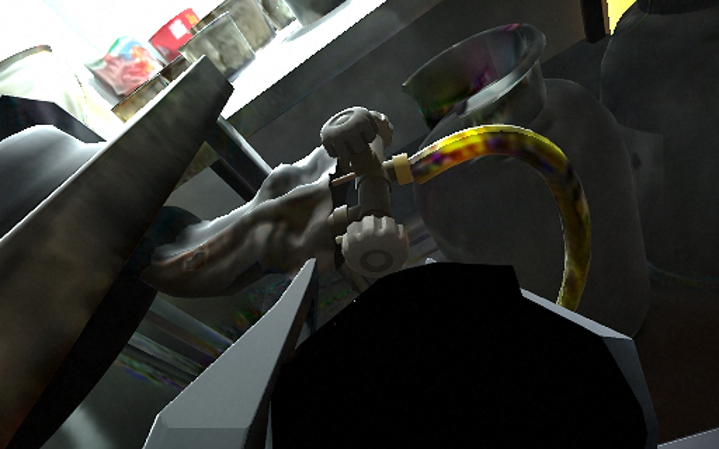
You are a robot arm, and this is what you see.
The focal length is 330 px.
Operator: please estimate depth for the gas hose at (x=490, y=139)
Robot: It's about 16.7 centimetres away.
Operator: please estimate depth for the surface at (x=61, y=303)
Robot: It's about 14.5 centimetres away.
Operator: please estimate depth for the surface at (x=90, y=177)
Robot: It's about 18.3 centimetres away.
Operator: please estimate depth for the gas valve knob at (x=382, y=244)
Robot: It's about 13.2 centimetres away.
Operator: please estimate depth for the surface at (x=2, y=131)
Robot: It's about 25.4 centimetres away.
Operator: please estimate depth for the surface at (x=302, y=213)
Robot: It's about 18.3 centimetres away.
